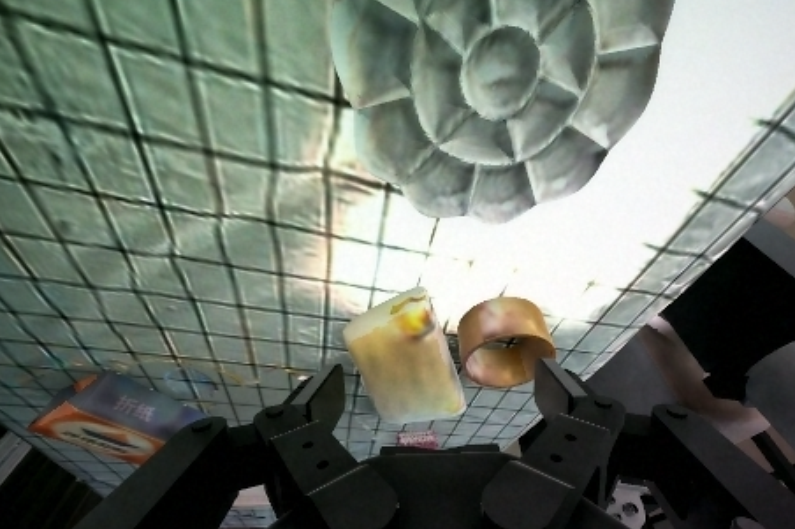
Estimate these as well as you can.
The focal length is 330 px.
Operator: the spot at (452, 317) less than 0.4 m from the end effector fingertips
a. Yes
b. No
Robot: a. Yes
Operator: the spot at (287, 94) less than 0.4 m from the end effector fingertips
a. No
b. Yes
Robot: b. Yes
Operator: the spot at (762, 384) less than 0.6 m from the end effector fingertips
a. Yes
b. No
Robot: a. Yes
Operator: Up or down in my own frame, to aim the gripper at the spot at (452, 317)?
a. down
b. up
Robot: a. down
